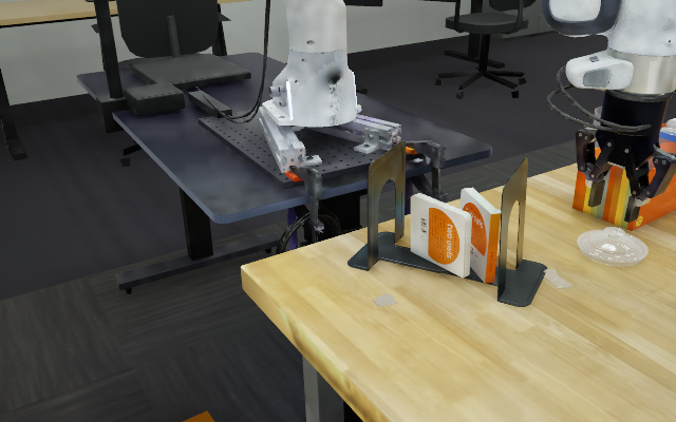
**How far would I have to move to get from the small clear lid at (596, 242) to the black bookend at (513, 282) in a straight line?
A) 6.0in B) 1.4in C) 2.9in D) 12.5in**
A

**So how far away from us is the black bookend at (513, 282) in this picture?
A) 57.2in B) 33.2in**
B

